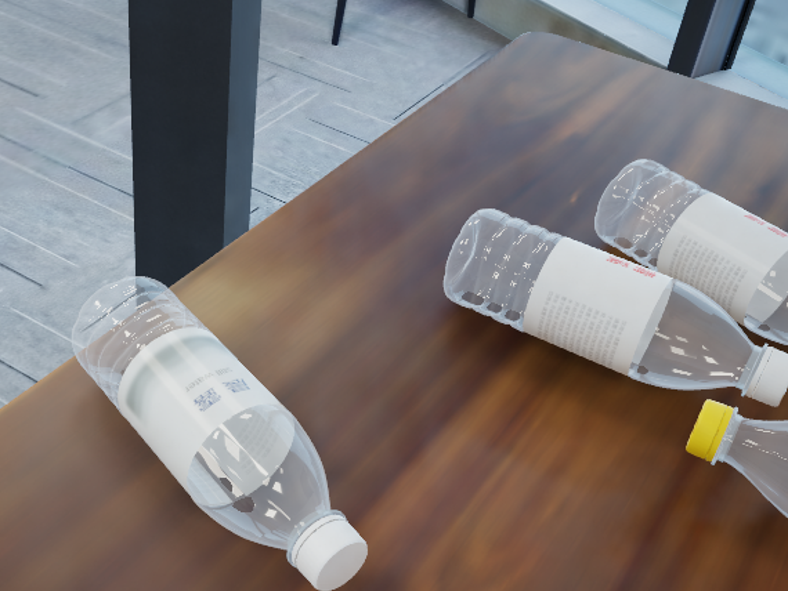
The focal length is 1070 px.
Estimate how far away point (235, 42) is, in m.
1.406
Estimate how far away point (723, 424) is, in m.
0.557
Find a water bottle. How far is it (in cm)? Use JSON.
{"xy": [662, 336], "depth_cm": 60.8}
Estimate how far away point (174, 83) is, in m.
1.441
